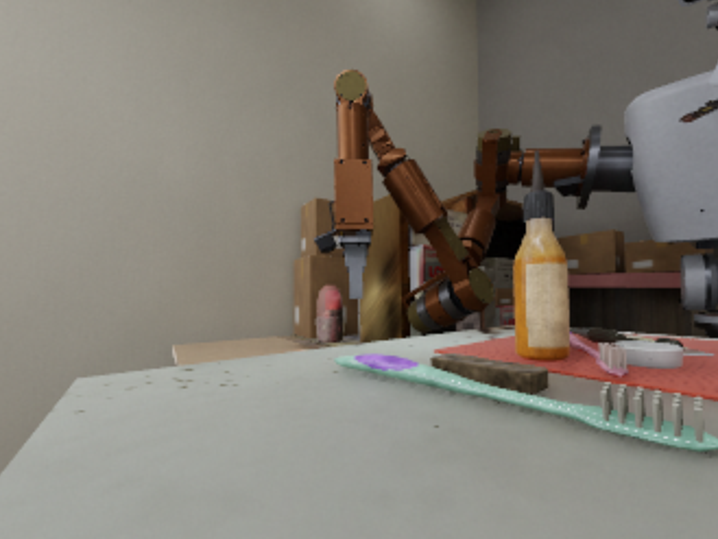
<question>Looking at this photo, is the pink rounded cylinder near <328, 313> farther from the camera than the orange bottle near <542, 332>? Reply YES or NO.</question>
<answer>YES</answer>
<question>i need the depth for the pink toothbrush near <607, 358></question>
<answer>approx. 14.5 cm</answer>
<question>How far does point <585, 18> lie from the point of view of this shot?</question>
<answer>approx. 117.0 cm</answer>
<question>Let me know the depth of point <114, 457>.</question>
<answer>approx. 10.0 cm</answer>
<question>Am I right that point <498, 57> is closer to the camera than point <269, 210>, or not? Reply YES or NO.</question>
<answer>NO</answer>
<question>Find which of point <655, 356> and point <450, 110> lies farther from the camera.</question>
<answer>point <450, 110></answer>
